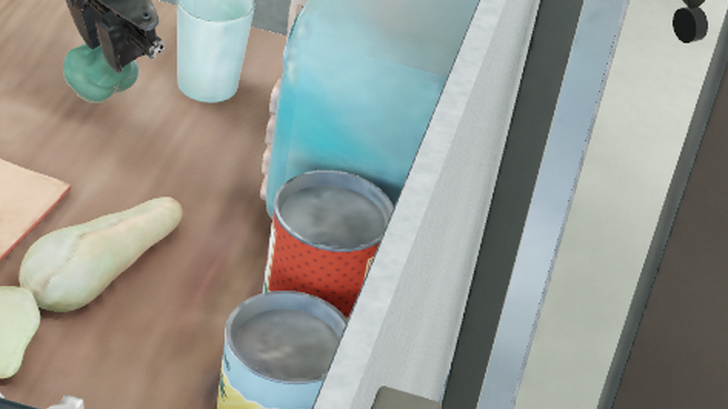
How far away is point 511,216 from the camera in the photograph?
933mm

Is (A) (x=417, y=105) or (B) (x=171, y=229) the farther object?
(B) (x=171, y=229)

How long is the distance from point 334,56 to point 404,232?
0.395 m

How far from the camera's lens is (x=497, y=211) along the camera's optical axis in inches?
36.76

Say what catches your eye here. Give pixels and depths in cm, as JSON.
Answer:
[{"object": "toy vegetable", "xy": [53, 282], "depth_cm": 90.5}, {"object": "cup", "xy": [216, 54], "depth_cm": 107.0}]

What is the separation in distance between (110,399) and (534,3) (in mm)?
311

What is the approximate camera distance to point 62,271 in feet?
2.972

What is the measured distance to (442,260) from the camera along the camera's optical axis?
0.702 meters

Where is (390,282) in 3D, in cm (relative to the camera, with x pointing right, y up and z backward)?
(0.8, -2.4, -50.8)

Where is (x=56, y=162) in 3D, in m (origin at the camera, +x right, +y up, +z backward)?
(-0.191, 0.026, -1.030)

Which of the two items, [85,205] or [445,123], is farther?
[85,205]

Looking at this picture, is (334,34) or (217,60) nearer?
(334,34)

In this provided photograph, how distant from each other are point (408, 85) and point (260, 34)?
0.936 ft

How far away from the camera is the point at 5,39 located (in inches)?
44.16

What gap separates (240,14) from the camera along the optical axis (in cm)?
109.3

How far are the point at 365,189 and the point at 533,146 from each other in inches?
3.86

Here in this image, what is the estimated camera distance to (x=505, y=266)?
0.956 metres

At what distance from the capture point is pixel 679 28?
8.326ft
